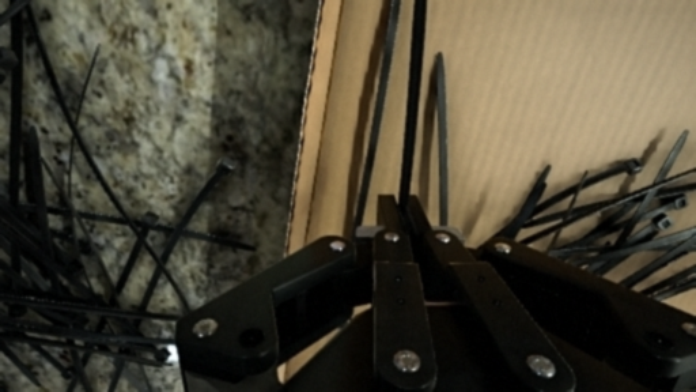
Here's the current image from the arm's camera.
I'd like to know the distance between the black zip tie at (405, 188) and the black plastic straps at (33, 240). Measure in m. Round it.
About 0.20 meters

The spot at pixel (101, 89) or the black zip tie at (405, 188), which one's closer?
The black zip tie at (405, 188)

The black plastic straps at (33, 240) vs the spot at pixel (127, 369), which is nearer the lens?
The black plastic straps at (33, 240)

